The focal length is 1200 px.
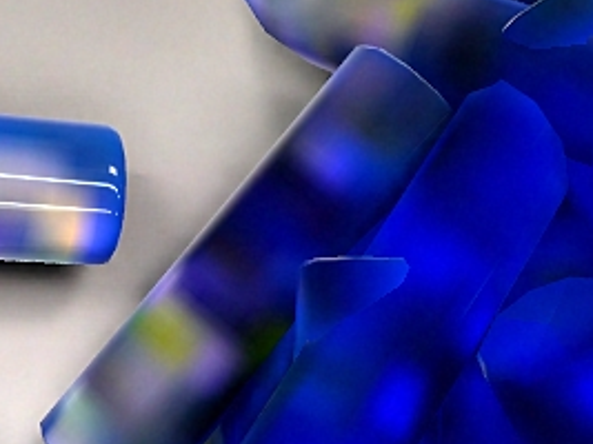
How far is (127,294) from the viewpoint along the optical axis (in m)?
0.17

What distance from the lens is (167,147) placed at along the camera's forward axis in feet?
0.57

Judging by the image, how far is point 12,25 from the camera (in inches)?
6.70

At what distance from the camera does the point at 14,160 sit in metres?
0.15

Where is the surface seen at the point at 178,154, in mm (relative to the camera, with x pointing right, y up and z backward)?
(-17, 10, -173)

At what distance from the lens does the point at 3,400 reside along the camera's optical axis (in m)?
0.16

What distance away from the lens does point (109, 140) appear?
0.500 feet

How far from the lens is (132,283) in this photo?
0.17 m

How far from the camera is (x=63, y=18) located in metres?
0.17

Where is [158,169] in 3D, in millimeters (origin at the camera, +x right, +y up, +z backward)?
(-19, 7, -171)

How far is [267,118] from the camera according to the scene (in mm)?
178

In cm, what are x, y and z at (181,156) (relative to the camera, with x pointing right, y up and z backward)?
(-1.6, 0.9, -17.3)
